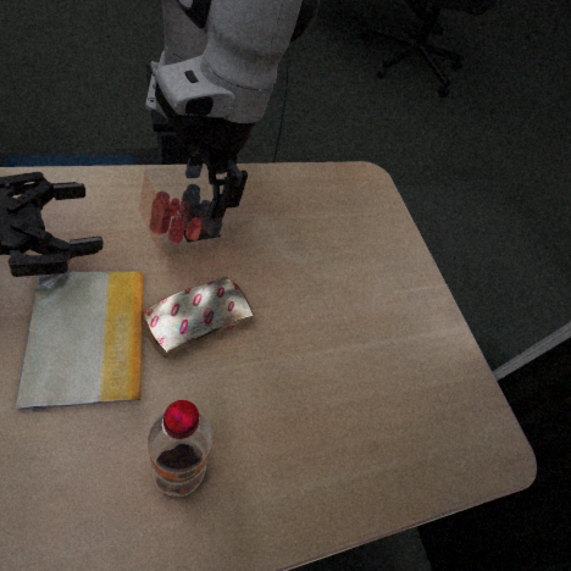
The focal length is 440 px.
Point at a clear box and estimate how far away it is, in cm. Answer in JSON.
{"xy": [181, 212], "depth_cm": 61.6}
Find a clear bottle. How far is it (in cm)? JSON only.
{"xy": [188, 467], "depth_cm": 41.3}
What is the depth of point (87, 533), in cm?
51.0
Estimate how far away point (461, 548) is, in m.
0.906
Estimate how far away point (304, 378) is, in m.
0.678
